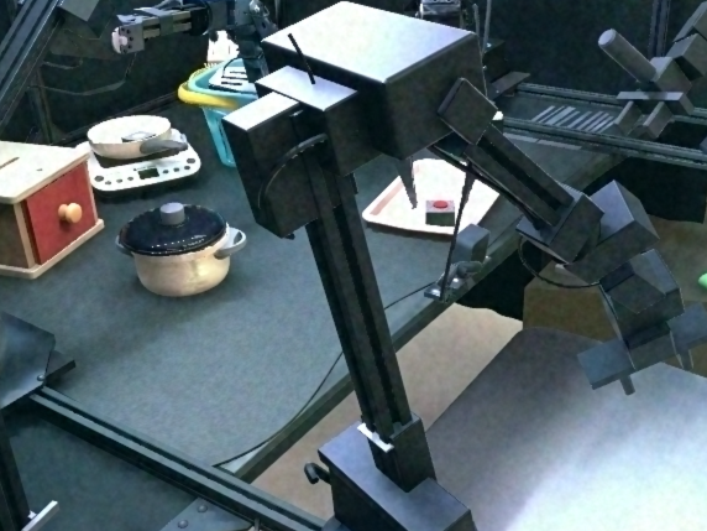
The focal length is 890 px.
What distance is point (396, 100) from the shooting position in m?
0.357

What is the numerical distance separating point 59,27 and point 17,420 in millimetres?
381

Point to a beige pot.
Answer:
(210, 272)

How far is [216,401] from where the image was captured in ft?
2.694

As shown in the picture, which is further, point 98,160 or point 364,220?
point 98,160

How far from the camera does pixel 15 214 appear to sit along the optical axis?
101.0cm

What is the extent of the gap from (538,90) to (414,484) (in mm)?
1143

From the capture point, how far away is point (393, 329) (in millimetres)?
917

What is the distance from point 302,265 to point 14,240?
334 millimetres

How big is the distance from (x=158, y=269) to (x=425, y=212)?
1.106 feet

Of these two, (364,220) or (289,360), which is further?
(364,220)

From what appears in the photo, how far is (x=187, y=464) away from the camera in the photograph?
28.53 inches

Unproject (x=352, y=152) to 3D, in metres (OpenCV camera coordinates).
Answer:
(0.000, -0.048, 0.378)

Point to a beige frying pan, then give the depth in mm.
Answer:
[110,131], 1338 mm

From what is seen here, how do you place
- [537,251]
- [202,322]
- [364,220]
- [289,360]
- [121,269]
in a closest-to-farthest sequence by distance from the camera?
1. [289,360]
2. [202,322]
3. [121,269]
4. [364,220]
5. [537,251]

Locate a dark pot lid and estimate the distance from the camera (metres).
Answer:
(181,235), 0.967 metres

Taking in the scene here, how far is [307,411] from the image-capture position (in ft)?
2.648

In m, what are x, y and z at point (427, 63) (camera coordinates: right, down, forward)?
(0.030, -0.081, 0.360)

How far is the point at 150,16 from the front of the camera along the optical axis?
101.6cm

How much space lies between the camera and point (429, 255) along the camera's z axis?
105.4cm
